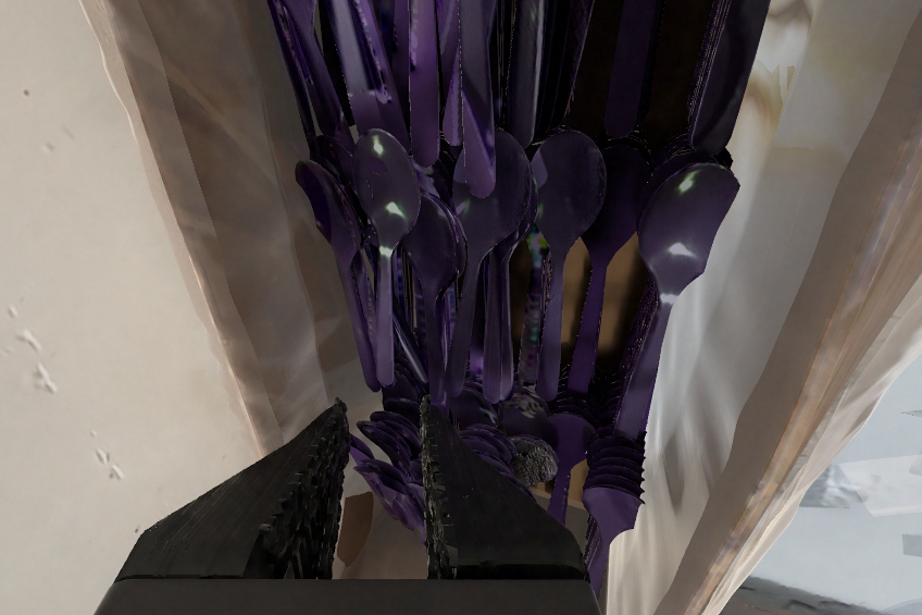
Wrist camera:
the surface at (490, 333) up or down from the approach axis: Down
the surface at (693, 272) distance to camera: 188 mm
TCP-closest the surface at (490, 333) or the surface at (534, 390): The surface at (490, 333)
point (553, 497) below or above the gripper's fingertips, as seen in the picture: Below
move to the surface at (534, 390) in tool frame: Right 80 mm, down 74 mm and forward 115 mm
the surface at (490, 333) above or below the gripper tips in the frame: Above
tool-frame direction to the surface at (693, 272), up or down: Up
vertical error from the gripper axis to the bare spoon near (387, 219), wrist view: Up 37 mm
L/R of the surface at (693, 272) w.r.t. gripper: Right
